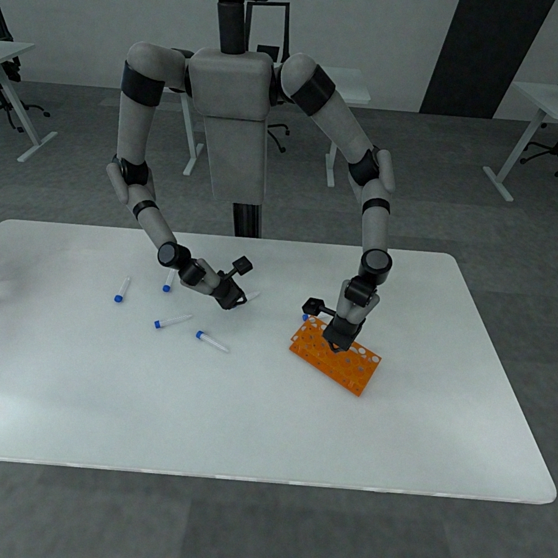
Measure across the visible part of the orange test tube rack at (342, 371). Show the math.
Real span ≈ 21.5 cm
Edges: (297, 330), (370, 377)
Span in pixels = √((370 − 297)² + (377 − 330)²) = 87 px
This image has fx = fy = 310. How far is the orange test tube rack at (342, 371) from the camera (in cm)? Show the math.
Distance from the camera = focal length × real span / span in pixels = 310 × 21.5 / 87 = 76.6 cm
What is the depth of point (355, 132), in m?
0.732
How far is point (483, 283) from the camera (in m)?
2.113
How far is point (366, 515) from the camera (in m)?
1.235
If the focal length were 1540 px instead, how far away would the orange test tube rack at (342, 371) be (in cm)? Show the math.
Distance from the camera = focal length × real span / span in pixels = 1540 × 21.5 / 87 = 380.6 cm
